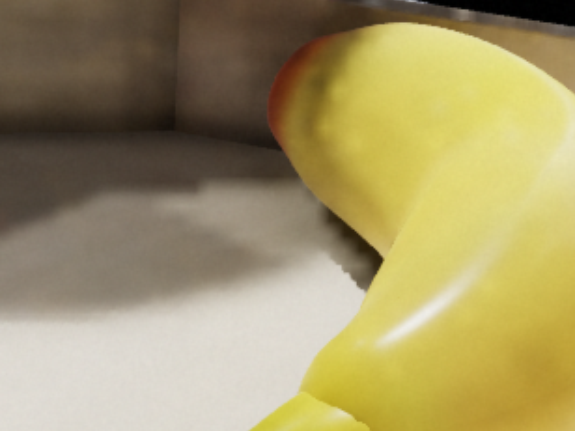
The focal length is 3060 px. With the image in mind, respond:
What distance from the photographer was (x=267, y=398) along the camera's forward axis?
1.336ft

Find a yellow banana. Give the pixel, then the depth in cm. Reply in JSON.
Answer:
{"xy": [525, 183], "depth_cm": 37.8}

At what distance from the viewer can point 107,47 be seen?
53.0 cm

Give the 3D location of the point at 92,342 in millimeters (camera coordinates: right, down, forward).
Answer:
(-27, 18, 425)

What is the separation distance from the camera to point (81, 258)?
463 mm

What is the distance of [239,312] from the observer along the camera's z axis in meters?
0.442

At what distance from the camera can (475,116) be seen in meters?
0.424

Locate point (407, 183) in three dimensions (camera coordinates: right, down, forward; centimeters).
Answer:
(1.7, -0.4, 43.0)

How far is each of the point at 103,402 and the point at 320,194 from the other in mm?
87

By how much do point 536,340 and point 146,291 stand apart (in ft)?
0.338

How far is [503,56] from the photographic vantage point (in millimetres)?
449

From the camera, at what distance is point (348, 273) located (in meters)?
0.463

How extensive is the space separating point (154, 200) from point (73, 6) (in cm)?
4.9

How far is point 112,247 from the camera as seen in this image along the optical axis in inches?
18.47
